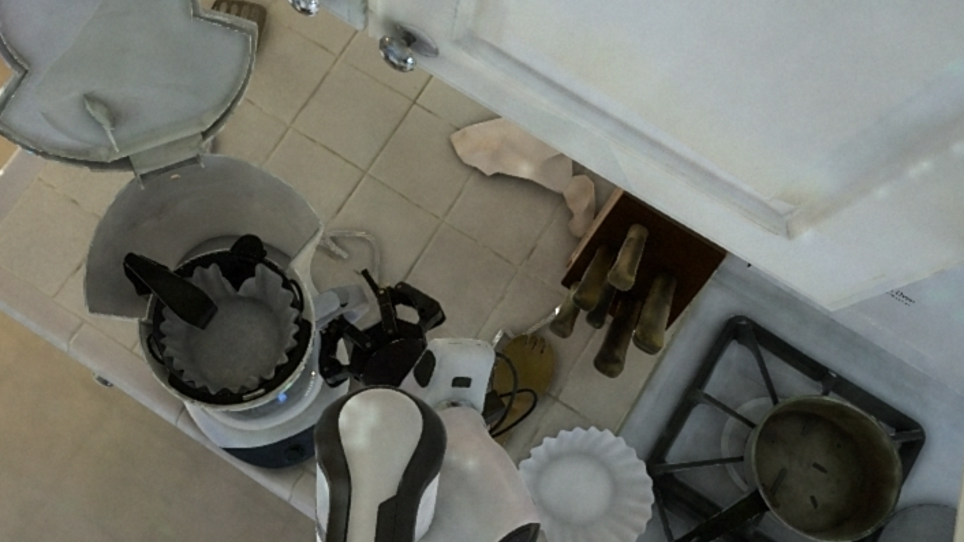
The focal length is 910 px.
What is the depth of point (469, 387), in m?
0.808
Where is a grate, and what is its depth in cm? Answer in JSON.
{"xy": [656, 458], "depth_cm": 105.3}
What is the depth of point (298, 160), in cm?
112.2
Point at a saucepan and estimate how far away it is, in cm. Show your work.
Pixel: (854, 478)
Edge pixels: (778, 402), (789, 528)
Size in the image = sqrt((789 - 778)^2 + (528 - 402)^2) = 126 px
Real size: about 13.3 cm
Distance = focal length * real size / size in the image = 910 * 13.3 / 126 = 96.1 cm
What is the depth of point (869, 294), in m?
0.569
